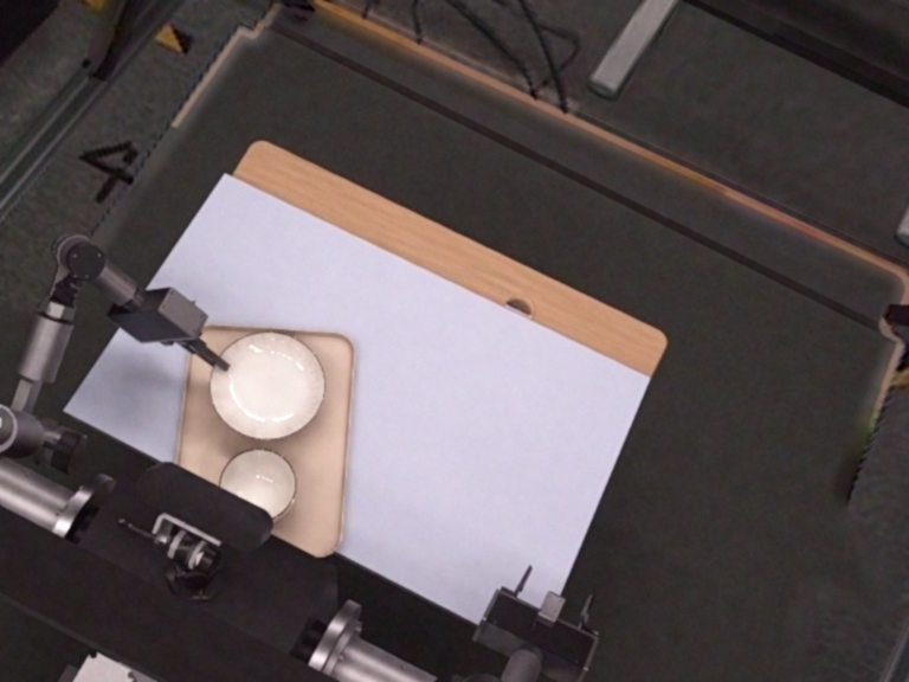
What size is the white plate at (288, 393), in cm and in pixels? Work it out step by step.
Real span ~ 18.0 cm
Edge pixels: (209, 385), (325, 385)
Apparent span = 325 - 209 = 116 px
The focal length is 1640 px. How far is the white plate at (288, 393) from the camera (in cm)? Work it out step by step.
Depth = focal length * real span / apparent span = 1640 * 18.0 / 116 = 254.5 cm
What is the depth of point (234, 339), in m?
2.650
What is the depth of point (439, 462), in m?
2.591
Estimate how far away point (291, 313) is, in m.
2.678
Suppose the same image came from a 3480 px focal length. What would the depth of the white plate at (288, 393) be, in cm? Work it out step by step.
Depth = focal length * real span / apparent span = 3480 * 18.0 / 116 = 540.0 cm
